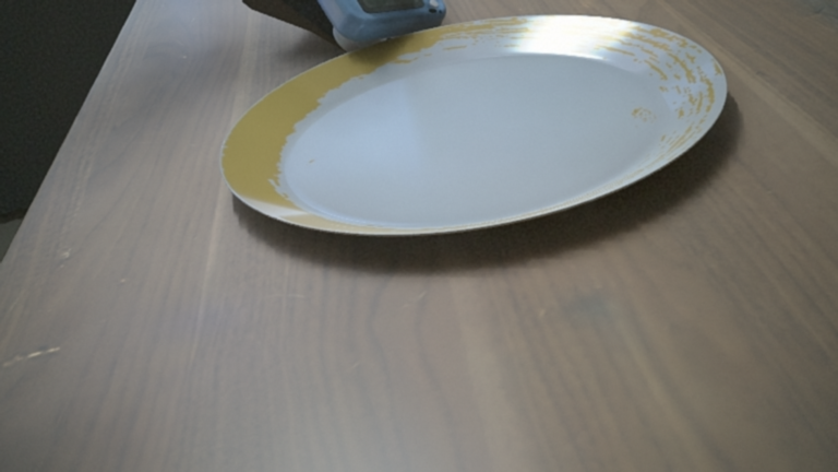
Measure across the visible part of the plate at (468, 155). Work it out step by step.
Real size ~ 25.7 cm
Edges: (220, 167), (726, 83)
Size in pixels = sqrt((726 - 220)**2 + (167 - 83)**2) = 513 px
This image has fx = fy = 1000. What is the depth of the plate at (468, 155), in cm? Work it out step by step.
Depth = focal length * real size / size in pixels = 1000 * 25.7 / 513 = 50.1 cm
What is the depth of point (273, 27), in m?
0.75
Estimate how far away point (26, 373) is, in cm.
40.4
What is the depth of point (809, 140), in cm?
45.7
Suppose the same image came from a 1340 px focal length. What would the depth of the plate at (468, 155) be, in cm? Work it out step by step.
Depth = focal length * real size / size in pixels = 1340 * 25.7 / 513 = 67.1 cm
